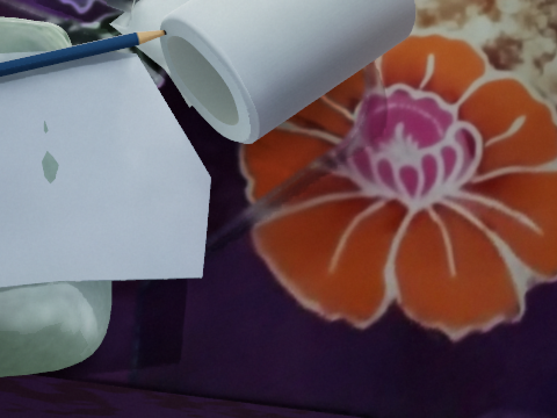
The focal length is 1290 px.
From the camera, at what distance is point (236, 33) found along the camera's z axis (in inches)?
24.03

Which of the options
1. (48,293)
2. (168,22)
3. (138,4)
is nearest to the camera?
(48,293)

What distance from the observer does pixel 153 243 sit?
609mm

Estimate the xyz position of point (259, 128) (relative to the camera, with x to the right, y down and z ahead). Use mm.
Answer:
(-9, -39, 628)

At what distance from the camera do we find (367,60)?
657mm

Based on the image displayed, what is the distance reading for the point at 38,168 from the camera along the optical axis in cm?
60.9

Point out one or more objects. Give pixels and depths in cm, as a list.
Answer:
- pale green folded towel (77, 322): 59.7 cm

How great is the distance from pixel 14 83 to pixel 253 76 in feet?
0.378

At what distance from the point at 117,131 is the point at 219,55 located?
6.3 centimetres

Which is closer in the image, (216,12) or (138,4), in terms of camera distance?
(216,12)

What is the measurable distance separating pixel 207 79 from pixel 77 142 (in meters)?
0.085

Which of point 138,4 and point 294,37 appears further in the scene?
point 138,4

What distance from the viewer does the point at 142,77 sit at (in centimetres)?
63.5

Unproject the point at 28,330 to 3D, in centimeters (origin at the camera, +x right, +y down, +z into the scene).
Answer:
(-11.4, 5.5, 59.0)

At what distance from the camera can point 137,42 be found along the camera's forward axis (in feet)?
2.078

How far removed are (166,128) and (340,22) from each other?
0.325 feet

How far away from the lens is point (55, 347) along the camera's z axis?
1.968 feet

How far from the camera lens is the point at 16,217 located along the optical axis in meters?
0.599
